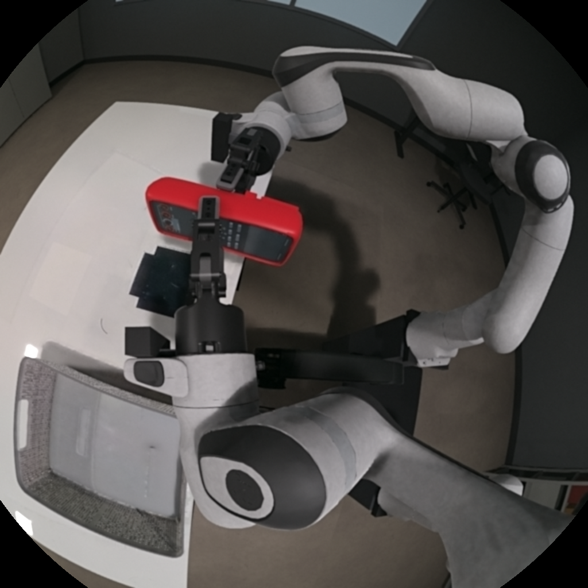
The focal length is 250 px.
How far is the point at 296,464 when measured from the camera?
0.119 meters

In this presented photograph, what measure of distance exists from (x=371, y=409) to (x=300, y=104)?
43.9 cm

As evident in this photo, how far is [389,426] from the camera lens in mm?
204

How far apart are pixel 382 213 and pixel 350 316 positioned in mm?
964

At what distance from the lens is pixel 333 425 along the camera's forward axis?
0.162m

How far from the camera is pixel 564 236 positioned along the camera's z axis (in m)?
0.241

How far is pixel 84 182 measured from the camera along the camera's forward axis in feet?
1.611

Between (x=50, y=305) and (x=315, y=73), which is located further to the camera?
(x=50, y=305)

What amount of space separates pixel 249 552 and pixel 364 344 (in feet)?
4.506

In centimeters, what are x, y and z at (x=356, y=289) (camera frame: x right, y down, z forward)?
(39.7, -3.1, 154.3)

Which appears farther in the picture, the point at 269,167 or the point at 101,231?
the point at 101,231

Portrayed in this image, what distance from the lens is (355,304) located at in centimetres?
150.5

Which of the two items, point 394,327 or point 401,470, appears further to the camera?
point 394,327

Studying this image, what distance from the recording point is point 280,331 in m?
1.318

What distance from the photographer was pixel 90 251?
0.454m

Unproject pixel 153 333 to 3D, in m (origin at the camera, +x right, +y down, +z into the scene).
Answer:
(-0.128, 0.036, 0.198)

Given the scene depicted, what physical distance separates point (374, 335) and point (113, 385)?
0.837 m
